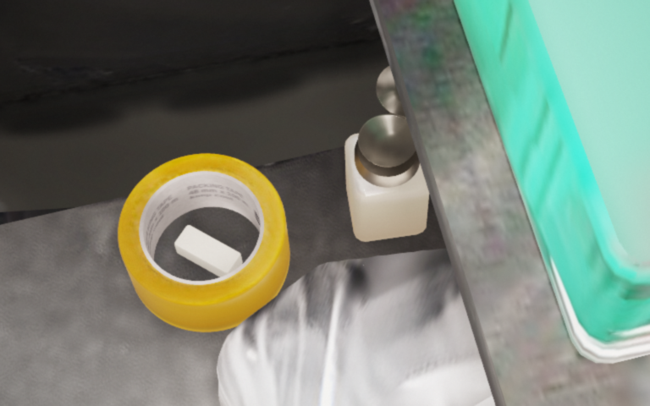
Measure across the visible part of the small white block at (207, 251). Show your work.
Actual size ≈ 2.1 cm
Edge pixels: (200, 266), (215, 239)
Size in the image = √((215 - 200)² + (266 - 239)²) = 31 px
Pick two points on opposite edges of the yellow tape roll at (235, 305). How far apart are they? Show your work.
Actual size ≈ 10.7 cm
Edge pixels: (128, 273), (284, 211)
Size in the image = √((284 - 128)² + (273 - 211)²) = 168 px
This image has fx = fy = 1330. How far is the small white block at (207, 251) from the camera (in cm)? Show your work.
Depth = focal length × actual size / size in the image = 1330 × 2.1 / 31 = 90.1 cm
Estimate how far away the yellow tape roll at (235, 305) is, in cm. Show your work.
Depth = focal length × actual size / size in the image = 1330 × 10.7 / 168 = 84.7 cm
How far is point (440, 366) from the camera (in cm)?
75.6
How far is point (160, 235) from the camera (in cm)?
90.8
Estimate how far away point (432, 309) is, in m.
0.773
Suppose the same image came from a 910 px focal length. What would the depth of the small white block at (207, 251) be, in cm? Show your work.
Depth = focal length × actual size / size in the image = 910 × 2.1 / 31 = 61.6 cm
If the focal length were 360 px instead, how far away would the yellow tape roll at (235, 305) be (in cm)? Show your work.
Depth = focal length × actual size / size in the image = 360 × 10.7 / 168 = 22.9 cm
